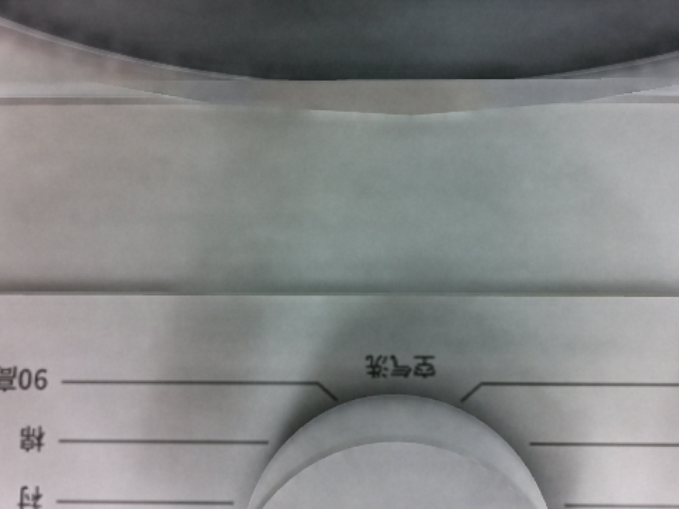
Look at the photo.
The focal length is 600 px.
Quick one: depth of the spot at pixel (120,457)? 10.9 cm
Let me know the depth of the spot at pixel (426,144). 11.3 cm
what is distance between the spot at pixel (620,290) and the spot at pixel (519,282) 1.8 cm
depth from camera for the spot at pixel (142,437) 10.9 cm
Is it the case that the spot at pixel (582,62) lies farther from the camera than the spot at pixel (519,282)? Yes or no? Yes
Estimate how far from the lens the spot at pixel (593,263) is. 10.7 cm
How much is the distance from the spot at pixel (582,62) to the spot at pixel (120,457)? 12.3 cm
